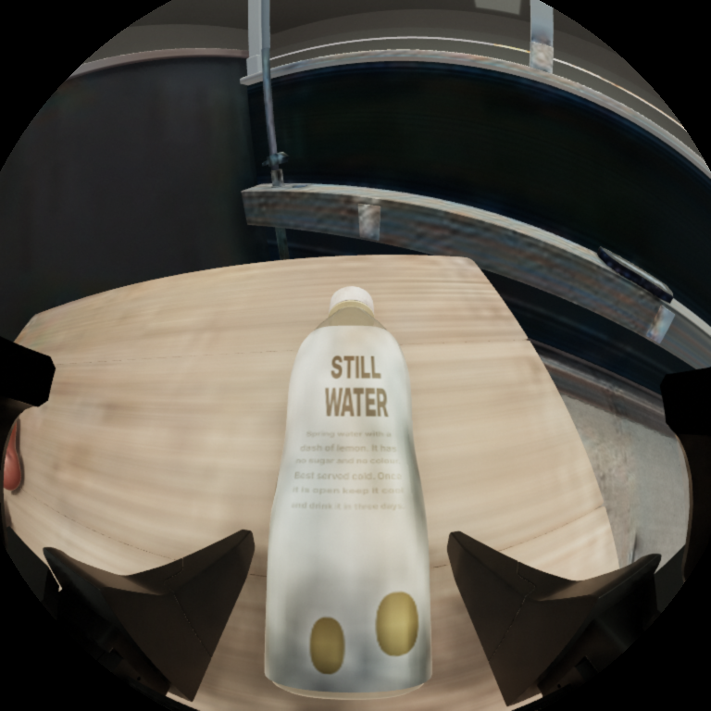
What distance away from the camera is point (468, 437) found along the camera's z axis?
0.151m

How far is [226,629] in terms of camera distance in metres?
0.074

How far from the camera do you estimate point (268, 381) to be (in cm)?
18.0

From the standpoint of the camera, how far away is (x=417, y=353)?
0.198m

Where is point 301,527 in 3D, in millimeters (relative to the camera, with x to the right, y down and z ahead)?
(-17, 53, 72)

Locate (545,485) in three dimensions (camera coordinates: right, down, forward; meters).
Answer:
(0.113, 0.077, 0.124)

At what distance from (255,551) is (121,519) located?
3.70 inches

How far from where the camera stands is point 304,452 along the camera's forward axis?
9.2 centimetres

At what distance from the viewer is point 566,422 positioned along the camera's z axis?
5.97 inches

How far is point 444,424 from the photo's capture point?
0.516ft

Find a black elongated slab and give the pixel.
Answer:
(650,286)

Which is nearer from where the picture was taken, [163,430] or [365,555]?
[365,555]

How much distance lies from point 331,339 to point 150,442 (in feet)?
0.470

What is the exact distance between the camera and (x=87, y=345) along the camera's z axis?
0.682ft

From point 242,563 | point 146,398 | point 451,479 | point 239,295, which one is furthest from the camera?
point 239,295

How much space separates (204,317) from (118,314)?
14.6cm

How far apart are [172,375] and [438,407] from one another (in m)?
0.196

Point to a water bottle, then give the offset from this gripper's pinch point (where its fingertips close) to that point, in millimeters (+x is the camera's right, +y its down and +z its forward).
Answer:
(331, 563), offset (-5, -16, -26)
